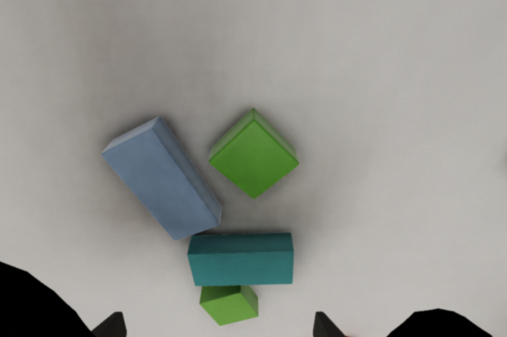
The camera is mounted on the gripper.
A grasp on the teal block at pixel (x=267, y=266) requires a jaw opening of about 3.1 cm.
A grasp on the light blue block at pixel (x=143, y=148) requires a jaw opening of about 3.1 cm.
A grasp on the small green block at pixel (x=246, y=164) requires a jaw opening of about 3.1 cm.
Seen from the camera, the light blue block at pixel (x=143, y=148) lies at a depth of 12.7 cm.
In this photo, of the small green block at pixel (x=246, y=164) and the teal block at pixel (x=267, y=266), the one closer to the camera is the small green block.
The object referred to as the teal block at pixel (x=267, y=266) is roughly 5.8 cm long.
